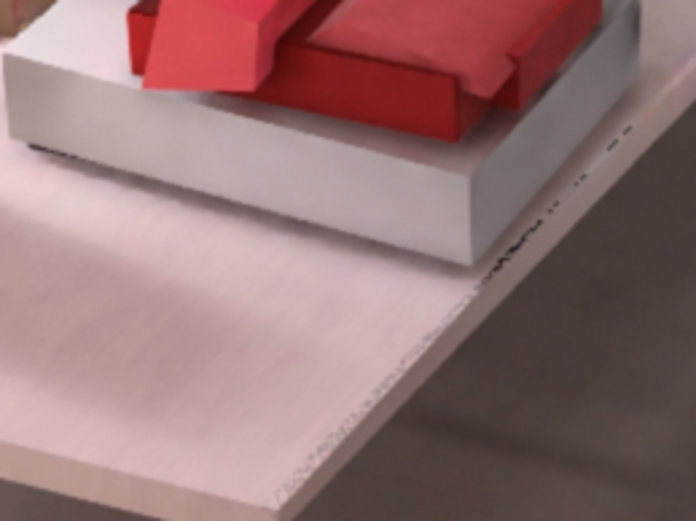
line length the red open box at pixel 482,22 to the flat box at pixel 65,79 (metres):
0.33
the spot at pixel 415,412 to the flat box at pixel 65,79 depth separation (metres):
1.07
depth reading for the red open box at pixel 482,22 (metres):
2.97
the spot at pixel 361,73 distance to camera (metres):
2.96
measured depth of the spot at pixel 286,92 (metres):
3.00
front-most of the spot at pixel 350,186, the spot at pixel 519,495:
spot at pixel 350,186
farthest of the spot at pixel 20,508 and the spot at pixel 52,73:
spot at pixel 20,508
